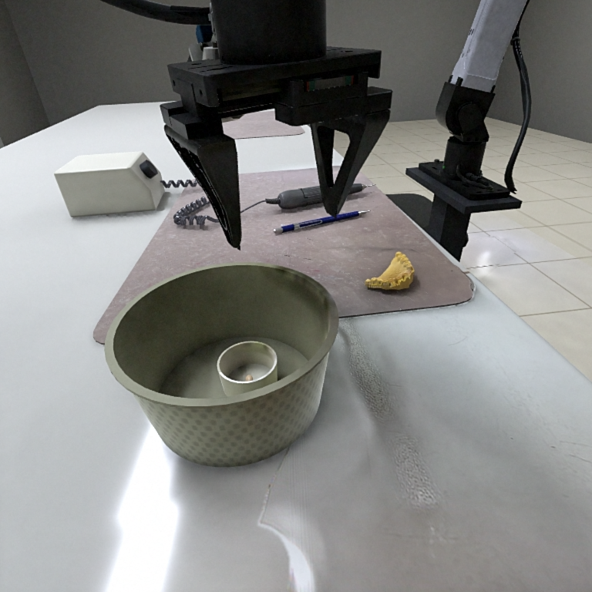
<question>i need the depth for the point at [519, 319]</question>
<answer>353 mm</answer>
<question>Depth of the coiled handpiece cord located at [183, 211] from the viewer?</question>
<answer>599 mm</answer>
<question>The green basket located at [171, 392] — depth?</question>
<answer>288 mm</answer>
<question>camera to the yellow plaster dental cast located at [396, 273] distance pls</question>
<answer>409 mm</answer>
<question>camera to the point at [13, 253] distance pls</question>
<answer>513 mm</answer>
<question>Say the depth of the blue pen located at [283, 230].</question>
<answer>527 mm</answer>
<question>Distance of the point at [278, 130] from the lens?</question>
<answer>1195 mm</answer>
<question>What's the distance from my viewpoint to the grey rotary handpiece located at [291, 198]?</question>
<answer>589 mm</answer>
